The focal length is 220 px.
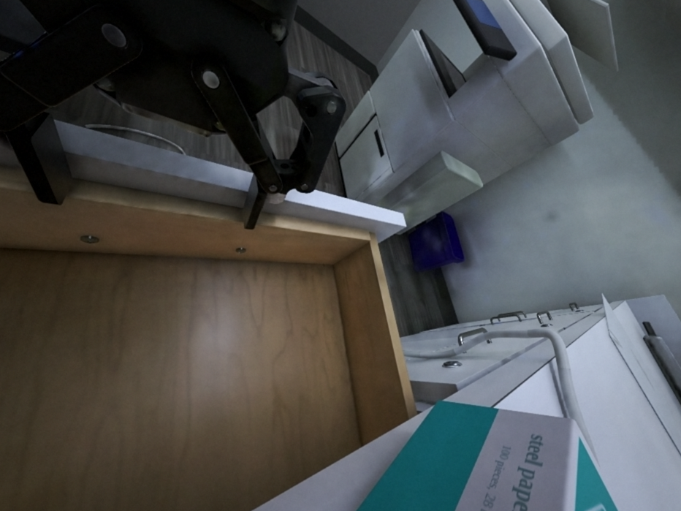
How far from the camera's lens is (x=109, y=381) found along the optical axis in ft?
0.531

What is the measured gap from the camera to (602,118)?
1041 mm

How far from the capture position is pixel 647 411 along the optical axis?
0.401 m

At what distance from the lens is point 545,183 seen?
1.196 m

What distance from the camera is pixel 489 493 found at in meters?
0.066

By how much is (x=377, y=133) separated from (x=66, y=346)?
134.7 cm

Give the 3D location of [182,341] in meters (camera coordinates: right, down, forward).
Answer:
(-0.136, 0.074, 0.192)

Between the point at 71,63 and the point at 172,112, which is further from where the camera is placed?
the point at 172,112

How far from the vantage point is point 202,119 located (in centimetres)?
10.0

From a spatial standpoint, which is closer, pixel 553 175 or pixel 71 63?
pixel 71 63

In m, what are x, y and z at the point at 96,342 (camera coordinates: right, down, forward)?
(-0.179, 0.064, 0.165)

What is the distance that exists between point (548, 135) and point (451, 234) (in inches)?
27.32

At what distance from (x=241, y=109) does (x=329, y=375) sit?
0.257m

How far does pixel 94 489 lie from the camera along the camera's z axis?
0.142 metres

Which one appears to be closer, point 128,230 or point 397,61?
point 128,230

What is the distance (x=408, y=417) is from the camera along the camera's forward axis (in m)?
0.196

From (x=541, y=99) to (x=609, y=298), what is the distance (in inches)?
36.49
